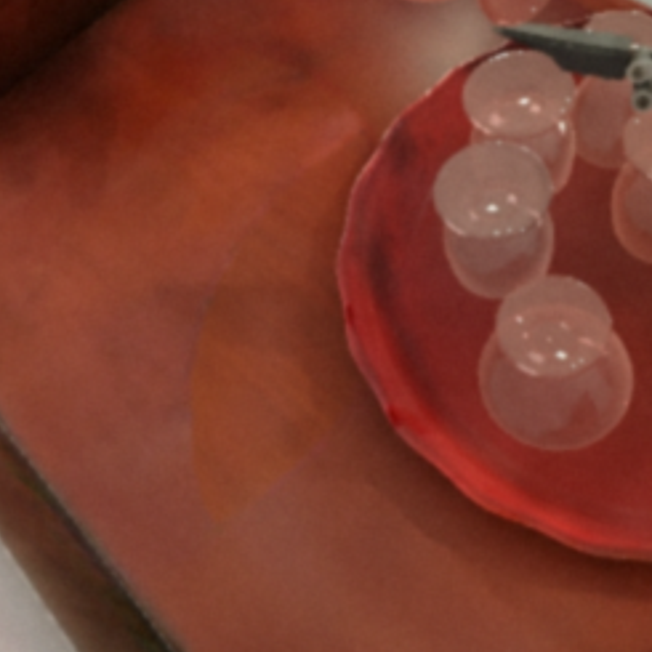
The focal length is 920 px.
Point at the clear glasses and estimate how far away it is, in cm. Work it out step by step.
Pixel: (573, 392)
Opposite edges: (513, 288), (586, 444)
Apparent size = √((586 − 513)² + (444 − 288)²) = 172 px
Actual size ≈ 9.8 cm
Depth = focal length × actual size ÷ apparent size = 920 × 9.8 ÷ 172 = 52.4 cm
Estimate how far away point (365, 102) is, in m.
0.680
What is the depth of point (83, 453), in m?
0.582
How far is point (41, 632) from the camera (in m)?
0.578
